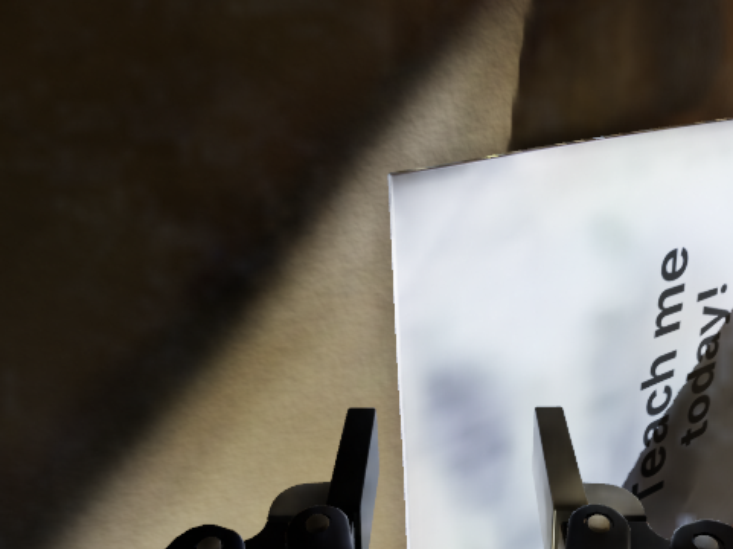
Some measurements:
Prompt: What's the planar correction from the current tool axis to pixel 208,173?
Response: left 7.4 cm; up 5.8 cm

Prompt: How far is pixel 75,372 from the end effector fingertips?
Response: approximately 11.7 cm

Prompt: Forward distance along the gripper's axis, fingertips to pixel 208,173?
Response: approximately 5.0 cm

